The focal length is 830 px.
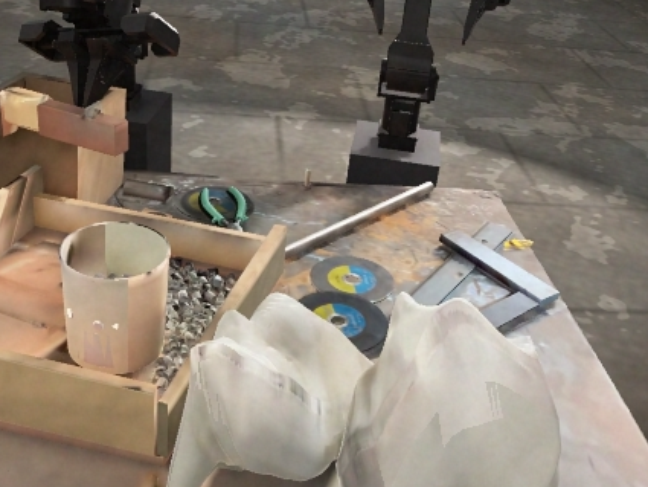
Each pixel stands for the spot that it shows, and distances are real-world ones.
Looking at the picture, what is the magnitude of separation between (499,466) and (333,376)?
170mm

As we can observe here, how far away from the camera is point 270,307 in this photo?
2.554 feet

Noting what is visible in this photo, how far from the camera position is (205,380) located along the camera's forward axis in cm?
58.2

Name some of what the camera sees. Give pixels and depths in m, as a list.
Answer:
- steel try square [505,309]: 0.937 m
- off-white plastic bag [275,411]: 0.640 m

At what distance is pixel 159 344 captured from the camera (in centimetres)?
79.3

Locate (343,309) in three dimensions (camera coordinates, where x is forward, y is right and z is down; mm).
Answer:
(913, 22, 72)

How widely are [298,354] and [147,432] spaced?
142 mm

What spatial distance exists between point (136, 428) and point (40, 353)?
0.164 metres

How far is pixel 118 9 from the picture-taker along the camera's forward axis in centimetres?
93.2

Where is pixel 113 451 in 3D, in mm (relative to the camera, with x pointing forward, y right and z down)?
(701, -176, 174)

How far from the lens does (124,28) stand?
2.923 ft

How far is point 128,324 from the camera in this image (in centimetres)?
74.9

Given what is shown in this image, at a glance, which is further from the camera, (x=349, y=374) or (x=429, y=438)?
(x=349, y=374)

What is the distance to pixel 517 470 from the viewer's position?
25.34 inches

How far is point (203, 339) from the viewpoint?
2.418ft

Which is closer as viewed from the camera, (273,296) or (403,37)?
(273,296)

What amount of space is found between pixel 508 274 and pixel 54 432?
0.546 m

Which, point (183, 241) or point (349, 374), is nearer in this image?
point (349, 374)
